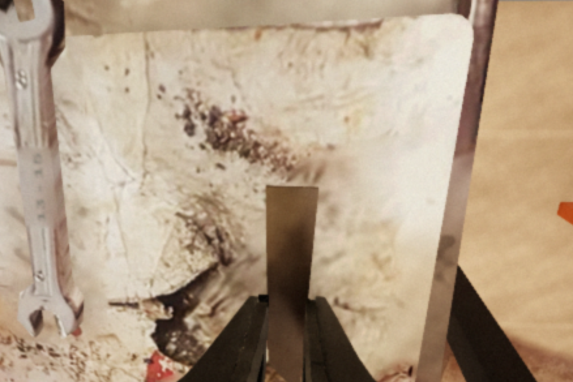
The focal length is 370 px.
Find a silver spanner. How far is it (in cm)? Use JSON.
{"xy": [38, 171], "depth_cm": 10.8}
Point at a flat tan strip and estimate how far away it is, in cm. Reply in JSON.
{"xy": [283, 201], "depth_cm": 8.3}
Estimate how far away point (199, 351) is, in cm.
13.7
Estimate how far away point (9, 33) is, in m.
0.094
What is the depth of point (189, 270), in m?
0.123
